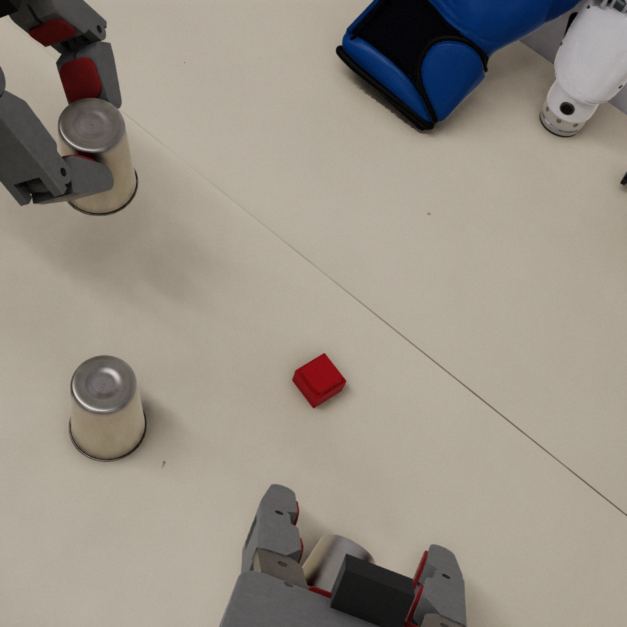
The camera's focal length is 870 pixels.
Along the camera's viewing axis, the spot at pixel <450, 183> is 881 mm out.
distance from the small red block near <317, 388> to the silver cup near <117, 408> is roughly 173 mm
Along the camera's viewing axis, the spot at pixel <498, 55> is 983 mm out.
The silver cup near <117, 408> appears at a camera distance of 621 mm.
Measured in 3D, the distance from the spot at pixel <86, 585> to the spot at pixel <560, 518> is 383 mm.
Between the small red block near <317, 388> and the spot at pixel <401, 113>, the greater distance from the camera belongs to the spot at pixel <401, 113>.
